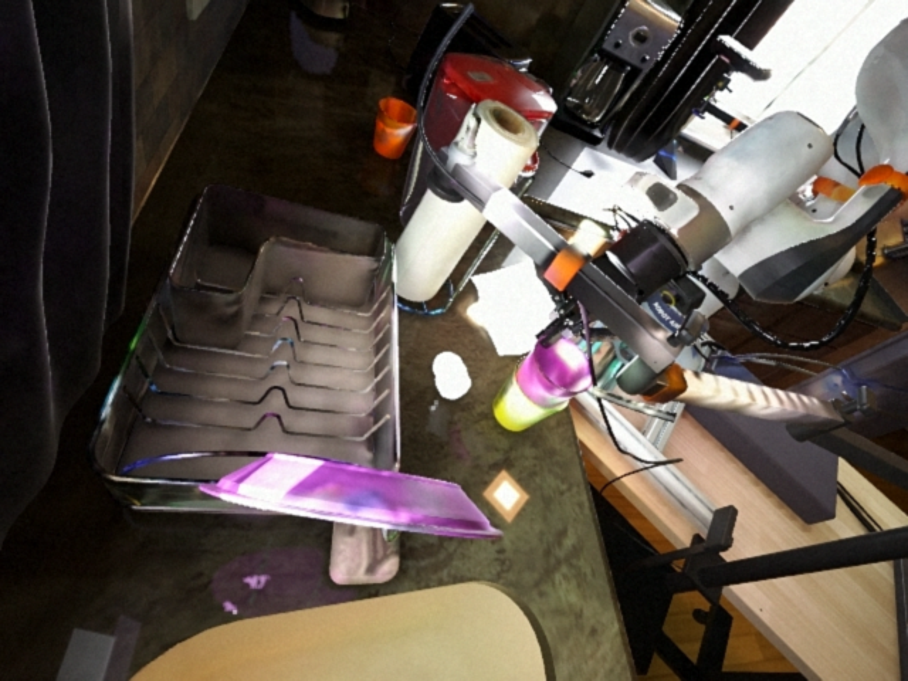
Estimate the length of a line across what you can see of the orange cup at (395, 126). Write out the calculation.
Physical size ≈ 11.0 cm
Endpoints: (391, 158), (399, 99)
Apparent size = √((399 - 391)² + (158 - 99)²) = 60 px
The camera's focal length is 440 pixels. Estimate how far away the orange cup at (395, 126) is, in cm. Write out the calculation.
Distance from the camera = focal length · physical size / apparent size = 440 · 11.0 / 60 = 80.7 cm
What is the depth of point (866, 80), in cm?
49.1
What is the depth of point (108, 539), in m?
0.372
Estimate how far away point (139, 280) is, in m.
0.512
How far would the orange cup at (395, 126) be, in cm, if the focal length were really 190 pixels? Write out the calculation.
Distance from the camera = focal length · physical size / apparent size = 190 · 11.0 / 60 = 34.8 cm
